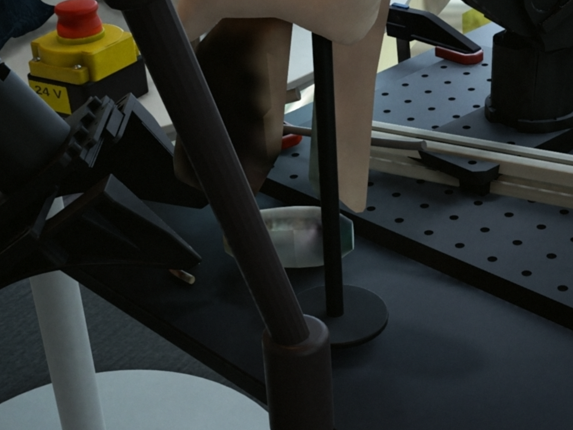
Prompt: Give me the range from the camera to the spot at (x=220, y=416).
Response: About 1822mm.

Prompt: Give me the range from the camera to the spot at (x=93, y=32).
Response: About 888mm.

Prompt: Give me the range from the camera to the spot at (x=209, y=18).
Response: About 540mm.

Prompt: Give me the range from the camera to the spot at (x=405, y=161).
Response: About 749mm.

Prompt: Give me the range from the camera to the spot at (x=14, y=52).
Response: About 1059mm.

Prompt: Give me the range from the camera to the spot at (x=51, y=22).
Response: About 1135mm.

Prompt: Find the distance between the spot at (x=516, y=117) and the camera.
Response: About 747mm.

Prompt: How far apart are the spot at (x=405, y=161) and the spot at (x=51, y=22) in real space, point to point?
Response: About 539mm.

